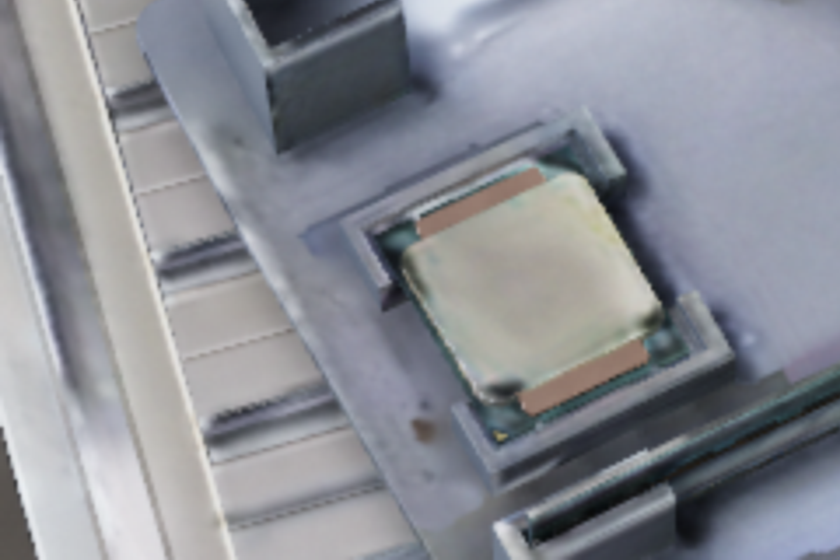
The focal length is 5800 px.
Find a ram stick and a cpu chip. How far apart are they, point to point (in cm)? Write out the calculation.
Ram stick: at (680, 460), depth ≈ 116.2 cm
Cpu chip: at (488, 253), depth ≈ 119.5 cm
Offset in the image plane ≈ 5.7 cm
Depth offset = 119.5 - 116.2 = 3.3 cm
Total distance = √(offset in the image plane² + depth offset²) = √(5.7² + 3.3²) = 6.6 cm
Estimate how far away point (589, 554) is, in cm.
116.1
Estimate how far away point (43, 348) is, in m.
1.204
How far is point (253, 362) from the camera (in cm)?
120.3
